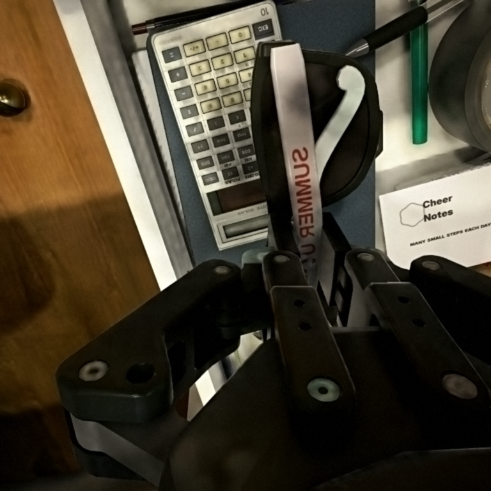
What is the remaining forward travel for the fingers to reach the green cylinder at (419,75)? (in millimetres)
About 133 millimetres.
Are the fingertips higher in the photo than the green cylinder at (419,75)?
No.
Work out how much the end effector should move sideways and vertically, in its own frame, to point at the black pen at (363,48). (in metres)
The gripper should go 0.049 metres right and 0.065 metres up.
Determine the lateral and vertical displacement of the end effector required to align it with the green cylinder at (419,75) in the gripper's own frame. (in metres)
Aligning the claw with the green cylinder at (419,75) in the gripper frame takes 0.097 metres right and 0.048 metres up.
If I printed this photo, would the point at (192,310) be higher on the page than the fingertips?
No.
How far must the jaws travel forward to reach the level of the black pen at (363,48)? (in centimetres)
About 10.4 centimetres, forward only.
